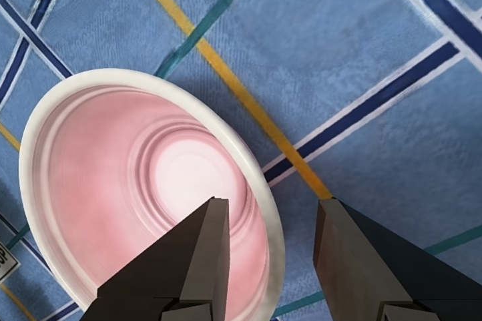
1. am I lined up on the point at 238,268 to within 0.94 in
(Y/N)
N.
